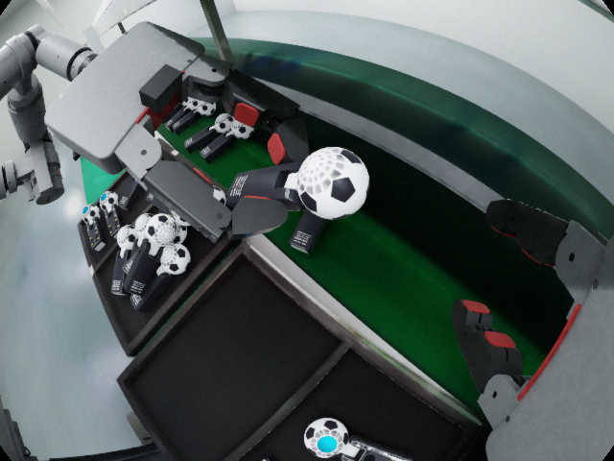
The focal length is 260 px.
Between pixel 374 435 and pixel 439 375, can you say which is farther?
pixel 439 375

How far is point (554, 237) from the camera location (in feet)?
0.41

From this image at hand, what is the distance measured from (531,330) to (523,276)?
118 millimetres

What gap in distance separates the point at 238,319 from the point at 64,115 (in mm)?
414

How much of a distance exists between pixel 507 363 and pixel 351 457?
0.27 m

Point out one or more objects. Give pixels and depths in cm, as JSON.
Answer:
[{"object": "soccer ball gadget", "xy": [112, 218], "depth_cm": 58.0}]

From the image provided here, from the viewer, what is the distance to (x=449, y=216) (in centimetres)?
49.8

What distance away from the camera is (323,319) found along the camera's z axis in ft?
1.32

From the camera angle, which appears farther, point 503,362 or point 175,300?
point 175,300

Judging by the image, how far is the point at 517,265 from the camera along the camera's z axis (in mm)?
416

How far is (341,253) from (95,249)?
67.3 cm

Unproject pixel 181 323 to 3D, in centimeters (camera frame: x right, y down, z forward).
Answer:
(-24.7, 18.3, 44.7)

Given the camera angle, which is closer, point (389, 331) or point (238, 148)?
point (389, 331)

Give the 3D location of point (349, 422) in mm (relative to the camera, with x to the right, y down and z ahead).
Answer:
(68, 304, 328)

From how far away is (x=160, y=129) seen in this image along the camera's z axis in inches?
33.92

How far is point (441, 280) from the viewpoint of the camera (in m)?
0.44

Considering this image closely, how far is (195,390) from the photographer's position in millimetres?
380

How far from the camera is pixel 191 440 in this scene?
329mm
